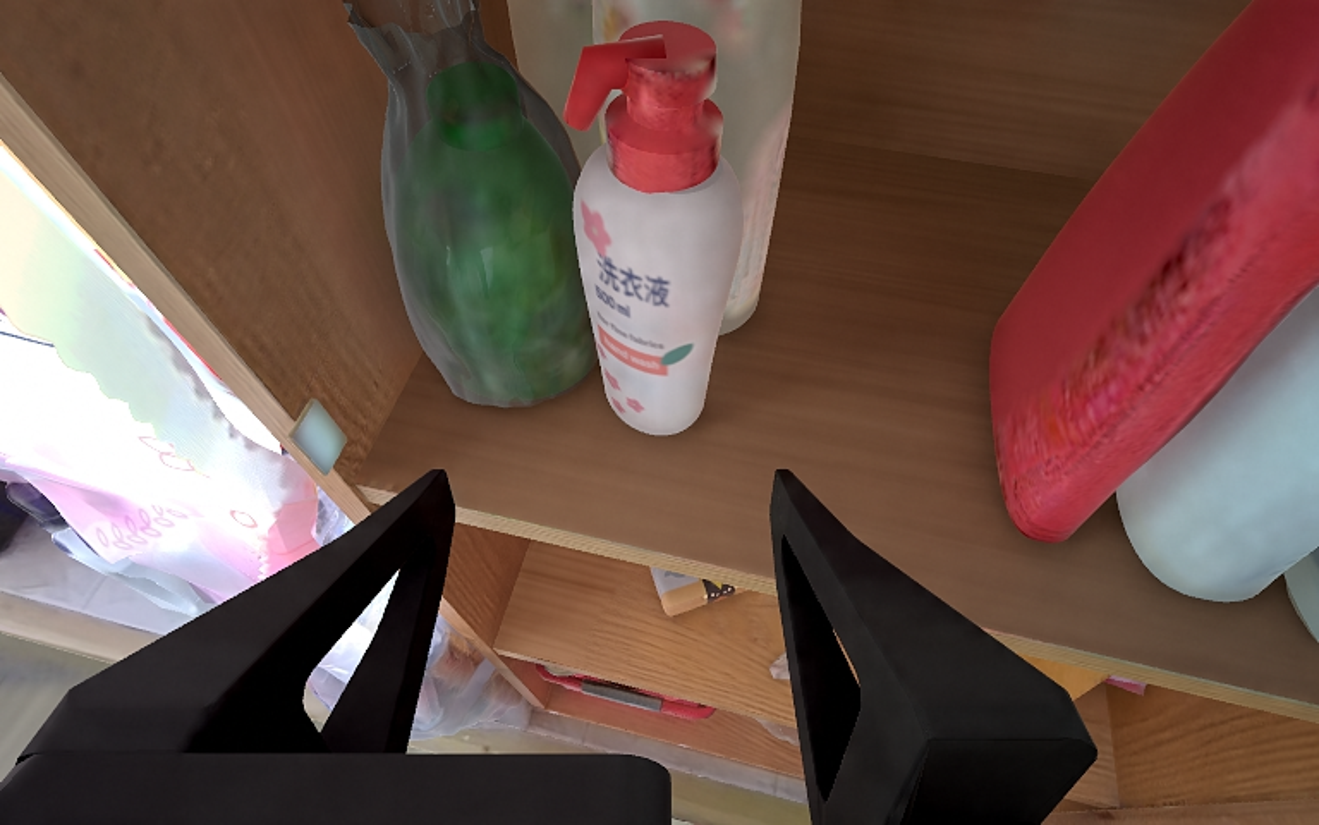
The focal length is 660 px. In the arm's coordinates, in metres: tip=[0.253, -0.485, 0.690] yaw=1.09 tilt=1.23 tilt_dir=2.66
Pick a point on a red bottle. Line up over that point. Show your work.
Red bottle: pixel (1215, 220)
Where the gripper would land: (649, 765)
Error right in the image ≈ 0.152 m
Error up in the image ≈ 0.066 m
Image right, in the arm's axes = (cos(yaw), sin(yaw)) = (cos(1.09), sin(1.09)) = (0.462, 0.887)
Image up, in the arm's axes = (-sin(yaw), cos(yaw)) = (-0.887, 0.462)
Move = error right × image right + error up × image up = 0.152 × (0.462, 0.887) + 0.066 × (-0.887, 0.462) = (0.012, 0.165) m
Target = tip + move = (0.253, -0.485) + (0.012, 0.165) = (0.265, -0.320) m
Distance to move = √(0.012² + 0.165²) = 0.165 m
Lined up before the move (within 0.02 m)? 0.165 ≥ 0.02, so no
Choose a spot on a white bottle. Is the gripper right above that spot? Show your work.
White bottle: pixel (668, 250)
Where the gripper would land: (649, 765)
Error right in the image ≈ 0.014 m
Error up in the image ≈ 0.079 m
Image right, in the arm's axes = (cos(yaw), sin(yaw)) = (cos(1.09), sin(1.09)) = (0.462, 0.887)
Image up, in the arm's axes = (-sin(yaw), cos(yaw)) = (-0.887, 0.462)
Move = error right × image right + error up × image up = 0.014 × (0.462, 0.887) + 0.079 × (-0.887, 0.462) = (-0.064, 0.049) m
Target = tip + move = (0.253, -0.485) + (-0.064, 0.049) = (0.189, -0.436) m
Distance to move = √((-0.064)² + 0.049²) = 0.081 m
Lined up (within 0.02 m)? 0.081 ≥ 0.02, so no
